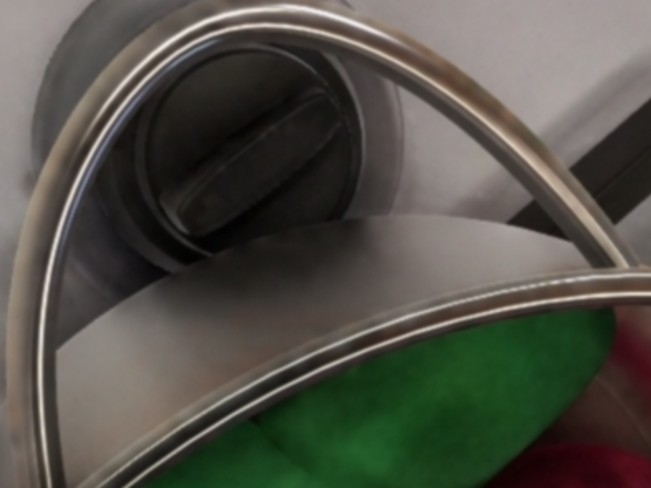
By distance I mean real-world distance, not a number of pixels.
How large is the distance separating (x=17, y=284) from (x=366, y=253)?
4.0 centimetres

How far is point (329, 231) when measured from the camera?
0.431ft

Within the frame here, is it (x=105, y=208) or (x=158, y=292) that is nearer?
(x=158, y=292)

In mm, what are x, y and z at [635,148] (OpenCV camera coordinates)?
(44, -13, 172)

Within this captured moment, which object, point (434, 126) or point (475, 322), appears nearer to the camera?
point (475, 322)

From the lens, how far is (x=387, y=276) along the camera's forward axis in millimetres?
106

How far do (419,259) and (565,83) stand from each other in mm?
74

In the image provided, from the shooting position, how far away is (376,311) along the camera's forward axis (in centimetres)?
9.6

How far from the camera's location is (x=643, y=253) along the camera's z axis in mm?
184

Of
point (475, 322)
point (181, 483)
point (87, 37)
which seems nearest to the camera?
point (475, 322)

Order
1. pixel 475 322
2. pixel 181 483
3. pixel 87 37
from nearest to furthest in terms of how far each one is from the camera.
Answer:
pixel 475 322
pixel 181 483
pixel 87 37

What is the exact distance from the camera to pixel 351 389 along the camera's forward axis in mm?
124

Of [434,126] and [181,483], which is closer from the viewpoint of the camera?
[181,483]

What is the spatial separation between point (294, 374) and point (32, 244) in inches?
0.82

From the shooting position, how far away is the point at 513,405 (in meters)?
0.14

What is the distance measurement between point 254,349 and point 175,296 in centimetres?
2.9

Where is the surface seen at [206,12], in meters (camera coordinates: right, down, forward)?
(-0.008, -0.016, 0.086)

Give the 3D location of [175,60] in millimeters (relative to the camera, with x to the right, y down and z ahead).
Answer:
(-11, -13, 86)

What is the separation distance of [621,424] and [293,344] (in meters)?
0.08

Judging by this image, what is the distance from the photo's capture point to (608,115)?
0.586 feet

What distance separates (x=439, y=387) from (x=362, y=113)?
5.0 centimetres

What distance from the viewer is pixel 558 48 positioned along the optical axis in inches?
6.88

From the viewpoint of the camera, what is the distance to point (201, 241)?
15.0 centimetres
